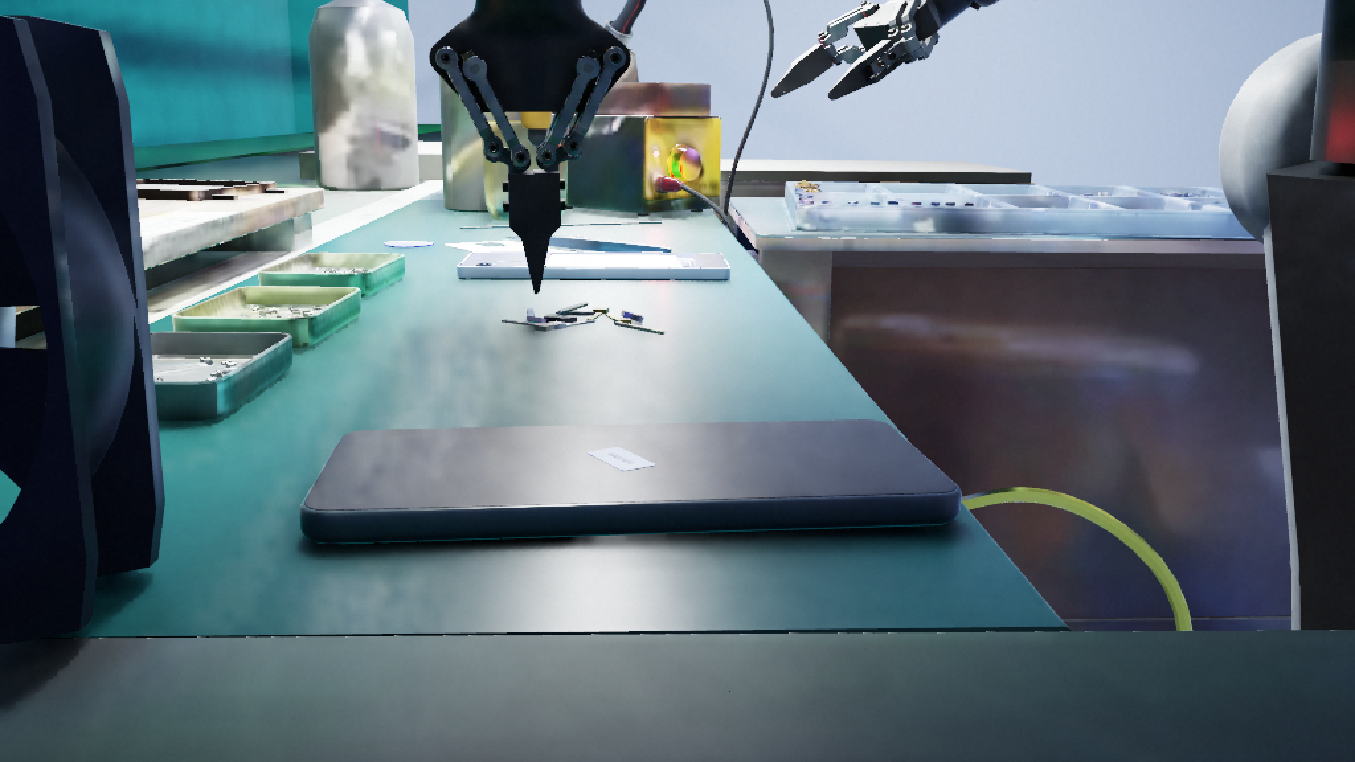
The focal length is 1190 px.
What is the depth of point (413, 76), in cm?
154.6
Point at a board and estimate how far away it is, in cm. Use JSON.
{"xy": [184, 232], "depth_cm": 61.9}
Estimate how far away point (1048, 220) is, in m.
1.015
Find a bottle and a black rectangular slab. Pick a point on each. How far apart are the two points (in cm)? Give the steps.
Bottle: at (383, 119), depth ≈ 150.8 cm
Black rectangular slab: at (425, 506), depth ≈ 28.6 cm
Gap in the image plane ≈ 47.6 cm
Depth gap = 150.8 − 28.6 = 122.2 cm
Total distance = √(gap in the image plane² + depth gap²) = √(47.6² + 122.2²) = 131.1 cm
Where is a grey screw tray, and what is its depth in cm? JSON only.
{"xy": [217, 381], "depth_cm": 39.5}
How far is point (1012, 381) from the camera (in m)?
1.139
